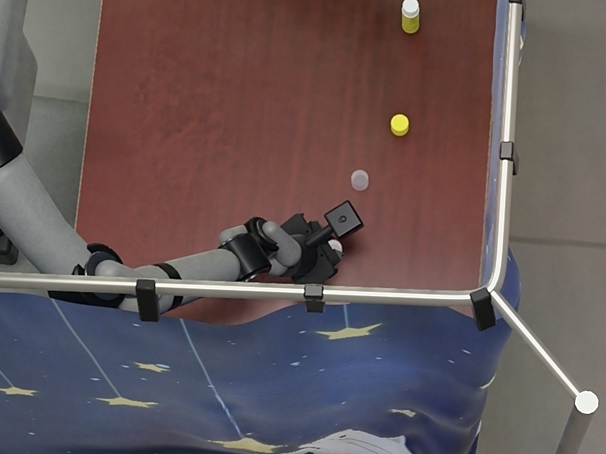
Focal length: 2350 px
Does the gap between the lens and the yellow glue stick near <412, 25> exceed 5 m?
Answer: no
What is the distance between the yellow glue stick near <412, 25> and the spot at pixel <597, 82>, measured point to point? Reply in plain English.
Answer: About 0.86 m.
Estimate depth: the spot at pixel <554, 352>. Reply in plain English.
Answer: About 4.13 m.
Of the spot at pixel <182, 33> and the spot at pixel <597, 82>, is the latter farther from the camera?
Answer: yes
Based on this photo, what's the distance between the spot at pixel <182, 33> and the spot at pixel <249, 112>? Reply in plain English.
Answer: Close to 0.16 m.
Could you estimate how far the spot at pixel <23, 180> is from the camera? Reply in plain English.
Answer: I'd say 2.88 m.
